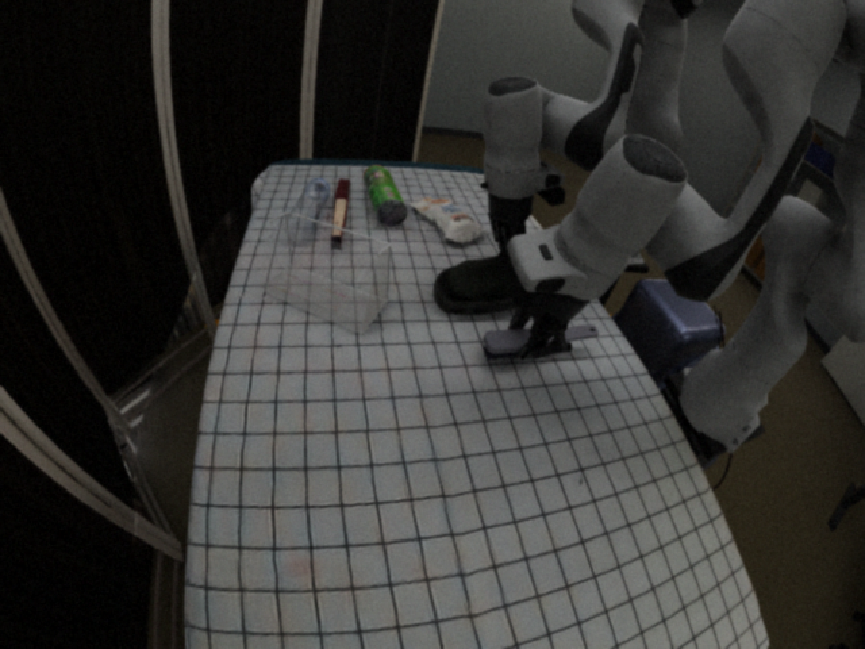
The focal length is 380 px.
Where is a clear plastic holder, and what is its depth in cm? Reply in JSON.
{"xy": [316, 250], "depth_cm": 54.4}
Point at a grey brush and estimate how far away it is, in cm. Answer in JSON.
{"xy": [507, 348], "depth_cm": 53.4}
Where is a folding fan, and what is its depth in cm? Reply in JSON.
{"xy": [341, 221], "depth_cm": 74.2}
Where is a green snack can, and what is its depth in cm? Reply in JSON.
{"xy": [376, 189], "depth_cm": 79.7}
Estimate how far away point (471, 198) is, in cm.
98.0
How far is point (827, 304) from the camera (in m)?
0.30
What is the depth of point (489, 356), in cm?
55.0
